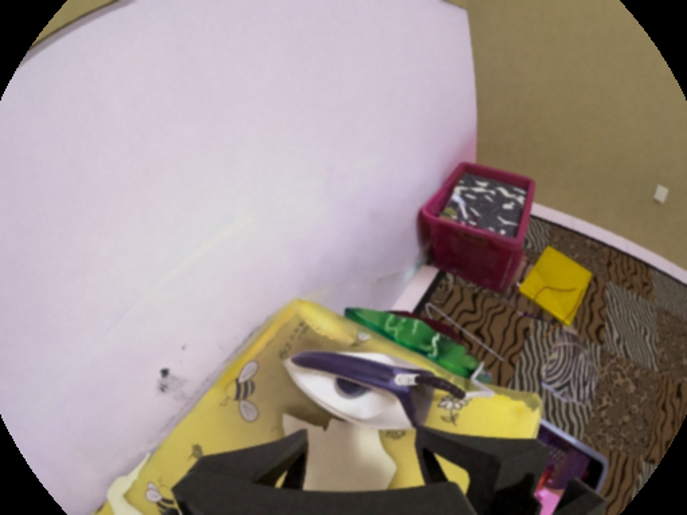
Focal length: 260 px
measured fingertip distance to point column 332, row 378 (centimeters) = 26.5
measured fingertip distance to point column 408, row 386 (centimeters) = 17.9
measured fingertip distance to point column 332, row 370 (centimeters) = 19.9
